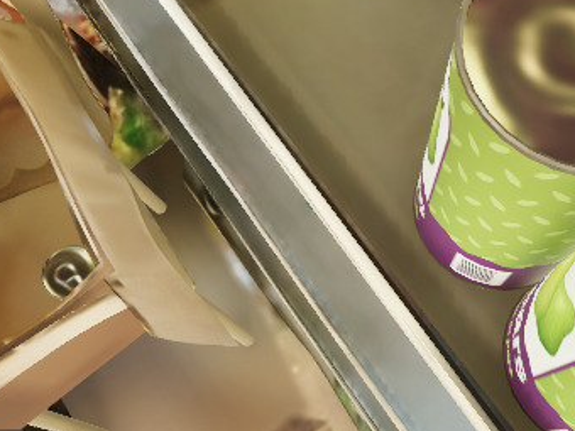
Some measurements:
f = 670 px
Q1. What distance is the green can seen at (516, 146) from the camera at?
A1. Estimated at 12 centimeters.

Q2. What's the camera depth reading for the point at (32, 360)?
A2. The point at (32, 360) sits about 58 centimeters away.

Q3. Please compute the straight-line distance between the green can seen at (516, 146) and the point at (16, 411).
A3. The distance is about 70 centimeters.

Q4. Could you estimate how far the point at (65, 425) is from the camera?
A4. Its depth is about 101 centimeters.

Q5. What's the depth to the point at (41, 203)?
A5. Maybe 85 centimeters.

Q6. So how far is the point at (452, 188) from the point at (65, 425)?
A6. It's about 97 centimeters.

